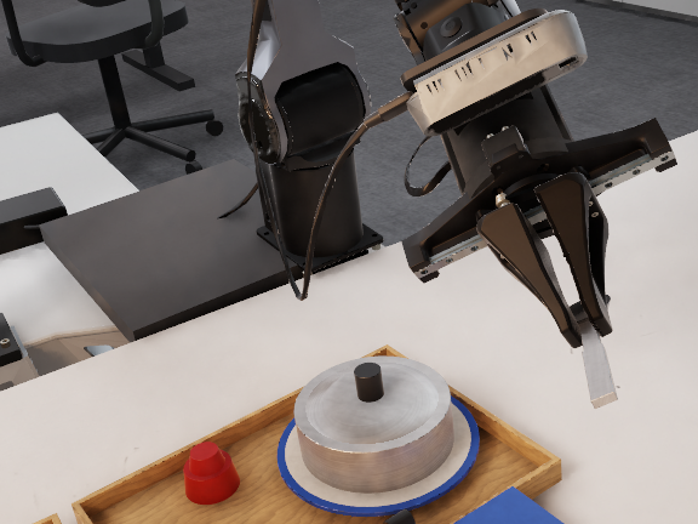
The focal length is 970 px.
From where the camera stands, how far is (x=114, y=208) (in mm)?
977

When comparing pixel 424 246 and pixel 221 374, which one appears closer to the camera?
pixel 424 246

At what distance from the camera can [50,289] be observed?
89.8cm

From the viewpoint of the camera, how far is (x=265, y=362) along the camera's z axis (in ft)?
2.34

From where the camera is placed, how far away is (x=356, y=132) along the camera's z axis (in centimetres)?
48.4

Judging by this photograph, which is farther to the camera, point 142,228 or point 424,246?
point 142,228

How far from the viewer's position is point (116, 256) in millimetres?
879

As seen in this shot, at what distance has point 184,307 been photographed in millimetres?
782

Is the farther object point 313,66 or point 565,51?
point 313,66

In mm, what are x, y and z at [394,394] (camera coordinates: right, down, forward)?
(27, 78, 574)

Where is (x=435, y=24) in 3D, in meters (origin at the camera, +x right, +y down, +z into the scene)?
(0.050, -0.138, 0.565)

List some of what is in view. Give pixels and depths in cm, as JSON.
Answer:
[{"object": "cover", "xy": [341, 410], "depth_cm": 56.7}, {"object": "small red stepped cylinder", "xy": [202, 471], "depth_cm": 57.6}, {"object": "plate", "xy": [458, 470], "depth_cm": 56.1}]

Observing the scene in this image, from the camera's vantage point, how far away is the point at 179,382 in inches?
27.71

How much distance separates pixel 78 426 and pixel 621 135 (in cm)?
41.4

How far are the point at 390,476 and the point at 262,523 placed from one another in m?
0.08

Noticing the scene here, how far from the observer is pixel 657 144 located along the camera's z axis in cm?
47.5

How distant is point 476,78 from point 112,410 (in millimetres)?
374

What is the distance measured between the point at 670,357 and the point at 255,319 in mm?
313
